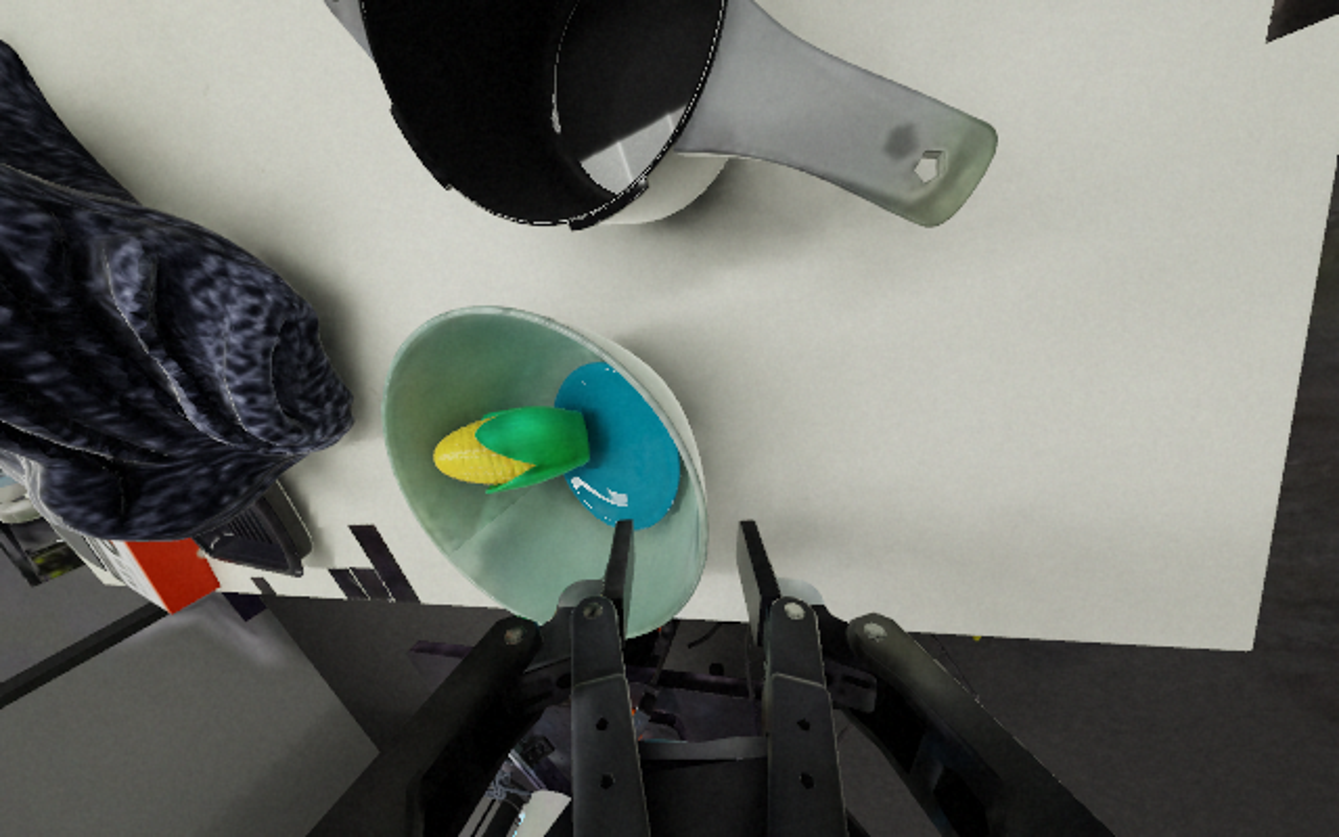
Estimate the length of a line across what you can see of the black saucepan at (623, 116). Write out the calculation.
Actual size ≈ 16.9 cm
Edge pixels: (391, 116), (972, 116)
Apparent size = 972 - 391 = 581 px
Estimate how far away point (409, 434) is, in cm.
19.9
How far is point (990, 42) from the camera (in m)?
0.134
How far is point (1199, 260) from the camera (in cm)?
13.7
